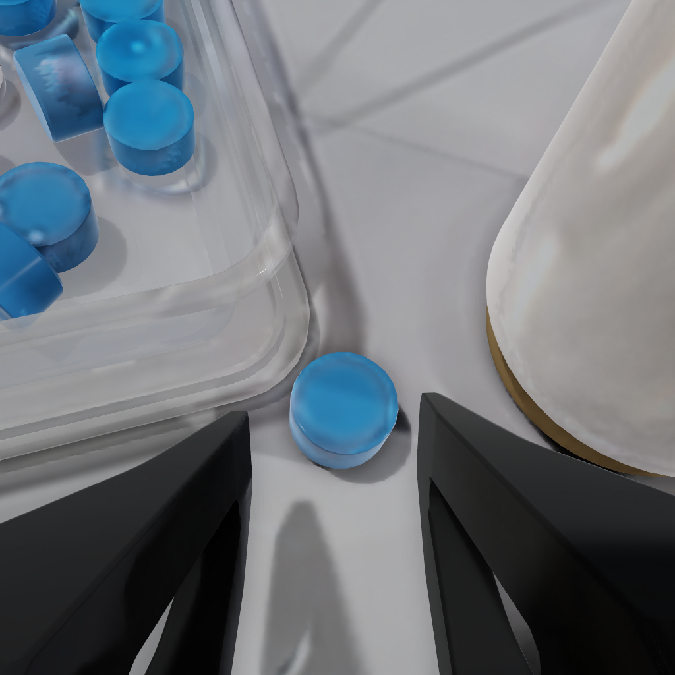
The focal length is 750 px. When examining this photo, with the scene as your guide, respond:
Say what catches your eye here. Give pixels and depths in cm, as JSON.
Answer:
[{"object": "short blue cylinder", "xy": [335, 389], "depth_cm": 13.6}]

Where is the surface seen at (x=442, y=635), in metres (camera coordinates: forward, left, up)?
(0.094, -0.013, -0.037)

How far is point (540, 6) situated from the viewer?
202 mm

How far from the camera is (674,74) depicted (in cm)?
8.6

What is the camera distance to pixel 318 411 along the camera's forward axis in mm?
134

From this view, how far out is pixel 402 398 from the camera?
0.15 meters

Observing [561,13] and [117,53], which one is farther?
[561,13]

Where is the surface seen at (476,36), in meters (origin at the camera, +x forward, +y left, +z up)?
(0.195, -0.036, 0.078)

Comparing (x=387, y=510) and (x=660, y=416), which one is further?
(x=387, y=510)

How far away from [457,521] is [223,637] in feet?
0.11

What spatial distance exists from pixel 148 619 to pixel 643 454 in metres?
0.10

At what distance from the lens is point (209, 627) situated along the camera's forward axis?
9.5 centimetres

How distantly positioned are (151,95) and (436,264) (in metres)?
0.07

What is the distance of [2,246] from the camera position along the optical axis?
13.2cm

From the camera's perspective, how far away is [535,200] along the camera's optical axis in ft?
0.41

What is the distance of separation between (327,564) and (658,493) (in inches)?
3.32

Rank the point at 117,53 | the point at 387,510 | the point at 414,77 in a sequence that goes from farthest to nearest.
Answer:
the point at 414,77, the point at 117,53, the point at 387,510

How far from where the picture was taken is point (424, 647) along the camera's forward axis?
131 mm
